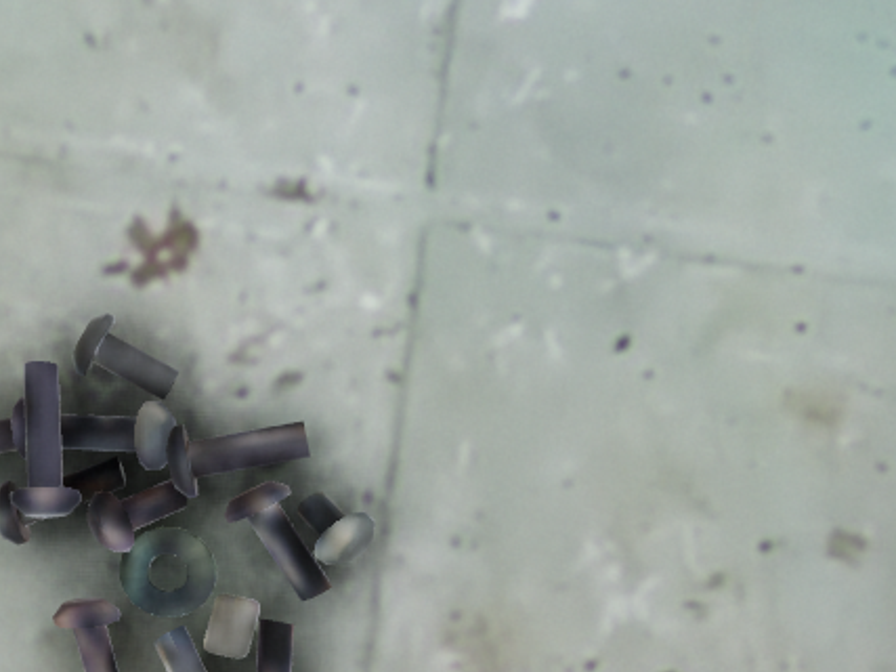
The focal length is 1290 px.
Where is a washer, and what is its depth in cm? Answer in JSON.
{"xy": [139, 563], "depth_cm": 17.5}
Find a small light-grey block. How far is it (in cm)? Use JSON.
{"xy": [238, 622], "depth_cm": 17.4}
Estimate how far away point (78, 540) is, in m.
0.18
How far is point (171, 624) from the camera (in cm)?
17.8
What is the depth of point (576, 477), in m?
0.18
